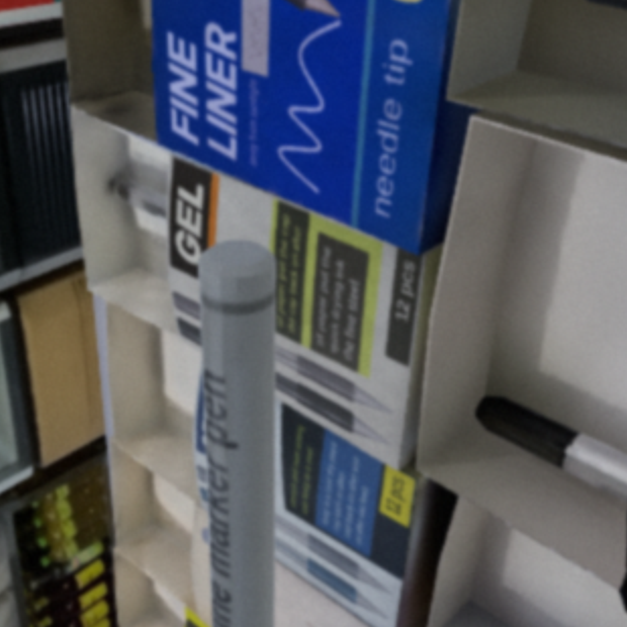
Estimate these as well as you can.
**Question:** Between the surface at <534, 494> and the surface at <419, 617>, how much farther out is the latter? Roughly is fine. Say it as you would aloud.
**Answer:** seven centimetres

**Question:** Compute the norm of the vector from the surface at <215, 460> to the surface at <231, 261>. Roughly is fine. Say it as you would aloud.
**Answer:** three centimetres

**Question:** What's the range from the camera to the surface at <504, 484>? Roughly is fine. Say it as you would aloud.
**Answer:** twenty-three centimetres

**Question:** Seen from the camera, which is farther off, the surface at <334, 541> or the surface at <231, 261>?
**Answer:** the surface at <334, 541>

